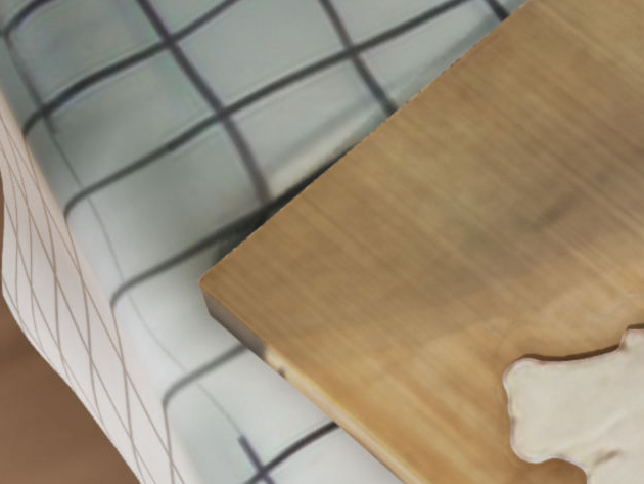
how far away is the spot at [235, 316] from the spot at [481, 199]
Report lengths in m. 0.081
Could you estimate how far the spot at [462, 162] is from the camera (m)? 0.747
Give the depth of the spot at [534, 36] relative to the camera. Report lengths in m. 0.770
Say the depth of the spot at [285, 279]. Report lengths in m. 0.730
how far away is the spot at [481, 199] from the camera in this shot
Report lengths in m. 0.739
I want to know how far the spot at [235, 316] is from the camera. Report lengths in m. 0.726
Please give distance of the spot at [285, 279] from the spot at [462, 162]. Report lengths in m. 0.065
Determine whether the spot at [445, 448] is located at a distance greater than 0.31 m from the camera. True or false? True.
